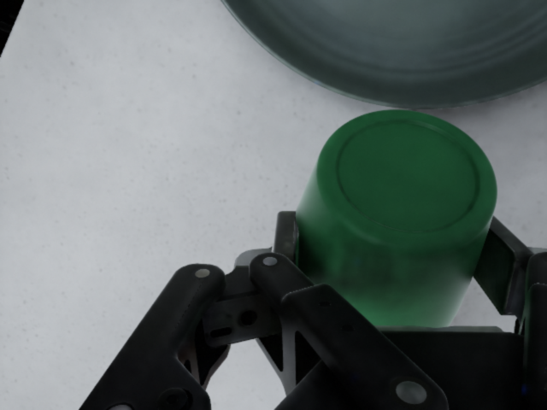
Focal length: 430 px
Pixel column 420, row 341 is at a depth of 9.2 centimeters.
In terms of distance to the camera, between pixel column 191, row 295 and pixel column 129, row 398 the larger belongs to pixel column 191, row 295.
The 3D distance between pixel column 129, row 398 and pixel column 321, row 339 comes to 3.7 centimeters.
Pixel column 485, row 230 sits 11.9 centimeters from the camera.
